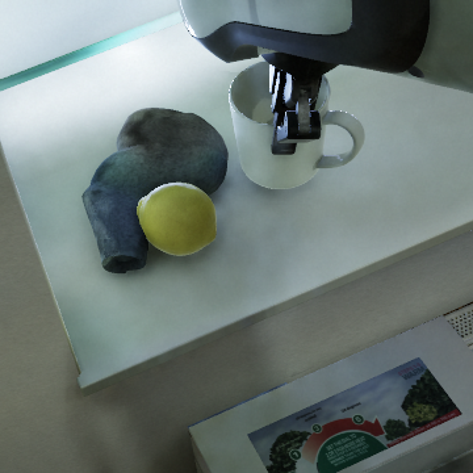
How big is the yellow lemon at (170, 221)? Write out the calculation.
Actual size: about 7.0 cm
Opposite edges: (144, 233), (214, 203)
Apparent size = sqrt((214 - 144)^2 + (233 - 203)^2) = 76 px
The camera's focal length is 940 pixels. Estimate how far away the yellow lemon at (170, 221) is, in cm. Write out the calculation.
Depth = focal length * actual size / apparent size = 940 * 7.0 / 76 = 86.6 cm
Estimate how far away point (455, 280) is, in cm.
97.2
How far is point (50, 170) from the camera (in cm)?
99.9
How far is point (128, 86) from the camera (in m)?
1.066
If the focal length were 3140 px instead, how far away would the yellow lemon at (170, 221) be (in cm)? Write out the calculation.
Depth = focal length * actual size / apparent size = 3140 * 7.0 / 76 = 289.2 cm
